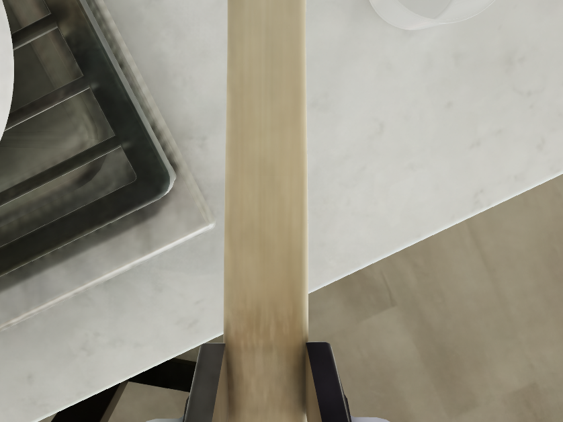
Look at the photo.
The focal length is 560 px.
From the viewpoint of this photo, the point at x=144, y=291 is 368 millimetres away.
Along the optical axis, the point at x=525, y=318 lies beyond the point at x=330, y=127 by 1021 millimetres.
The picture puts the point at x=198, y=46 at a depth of 342 millimetres.
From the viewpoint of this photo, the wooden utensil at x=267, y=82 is 144 millimetres away.
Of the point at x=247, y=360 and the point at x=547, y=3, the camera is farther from the point at x=547, y=3.
